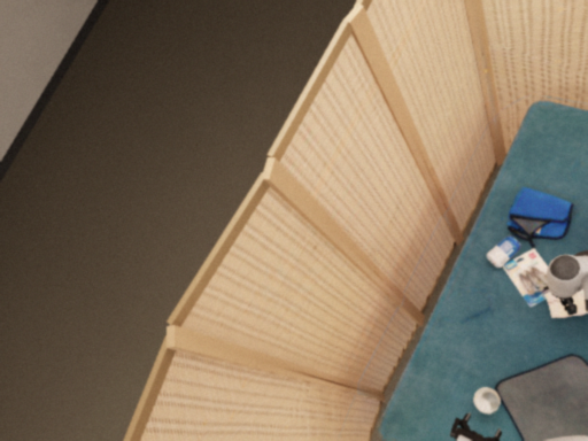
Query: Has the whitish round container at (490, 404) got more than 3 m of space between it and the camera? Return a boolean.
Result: false
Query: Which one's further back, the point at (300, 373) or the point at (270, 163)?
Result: the point at (300, 373)
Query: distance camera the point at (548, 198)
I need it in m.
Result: 1.92 m
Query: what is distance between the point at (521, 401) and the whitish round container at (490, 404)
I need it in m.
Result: 0.10 m
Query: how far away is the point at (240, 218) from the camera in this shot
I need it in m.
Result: 1.17 m
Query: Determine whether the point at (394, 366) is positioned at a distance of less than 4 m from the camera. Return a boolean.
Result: true
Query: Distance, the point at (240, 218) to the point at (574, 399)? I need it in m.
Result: 1.26 m
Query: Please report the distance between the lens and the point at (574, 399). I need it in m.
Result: 1.70 m
